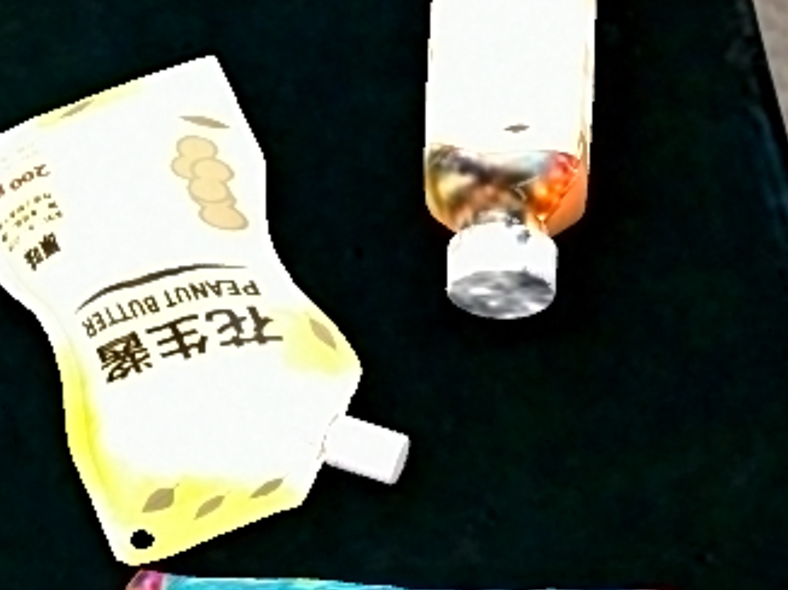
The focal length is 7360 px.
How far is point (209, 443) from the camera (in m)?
2.673
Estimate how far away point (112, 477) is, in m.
2.672
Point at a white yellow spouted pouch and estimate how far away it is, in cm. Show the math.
Location: (143, 279)
Endpoints: (58, 360), (278, 258)
Size in the image = √((278 − 58)² + (360 − 258)²) = 242 px
True size ≈ 9.0 cm
Depth = focal length × true size ÷ size in the image = 7360 × 9.0 ÷ 242 = 273.7 cm
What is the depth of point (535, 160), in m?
2.681
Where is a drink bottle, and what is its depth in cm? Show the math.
Location: (516, 163)
Endpoints: (430, 30), (594, 38)
Size in the image = √((594 − 430)² + (38 − 30)²) = 164 px
True size ≈ 6.0 cm
Depth = focal length × true size ÷ size in the image = 7360 × 6.0 ÷ 164 = 269.3 cm
